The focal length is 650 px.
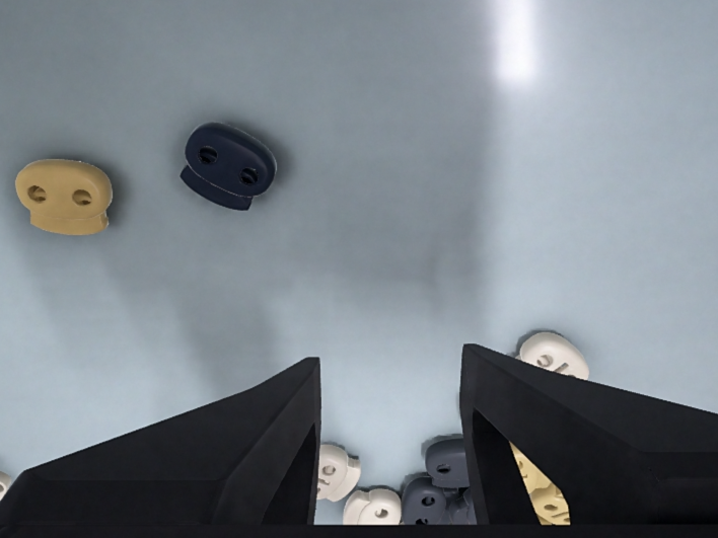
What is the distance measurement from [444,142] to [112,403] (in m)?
0.12

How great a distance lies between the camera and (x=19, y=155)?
14.4 cm

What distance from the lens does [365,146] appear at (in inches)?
5.60

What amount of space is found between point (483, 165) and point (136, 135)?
76mm

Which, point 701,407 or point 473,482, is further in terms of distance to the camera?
point 701,407

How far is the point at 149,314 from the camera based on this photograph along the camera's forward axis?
0.17 m

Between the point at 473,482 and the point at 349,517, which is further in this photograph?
the point at 349,517

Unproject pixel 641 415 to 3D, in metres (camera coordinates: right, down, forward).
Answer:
(0.029, 0.015, 0.066)

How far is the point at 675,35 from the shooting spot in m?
0.13

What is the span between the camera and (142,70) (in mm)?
134

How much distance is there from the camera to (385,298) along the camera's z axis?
6.43 inches

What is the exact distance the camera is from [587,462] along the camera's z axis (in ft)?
0.21

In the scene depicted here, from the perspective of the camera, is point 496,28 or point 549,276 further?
point 549,276

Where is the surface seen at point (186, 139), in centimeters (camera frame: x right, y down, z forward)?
(-3.7, -2.8, 14.2)

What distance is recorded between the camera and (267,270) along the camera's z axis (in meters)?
0.16

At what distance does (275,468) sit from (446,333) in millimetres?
96
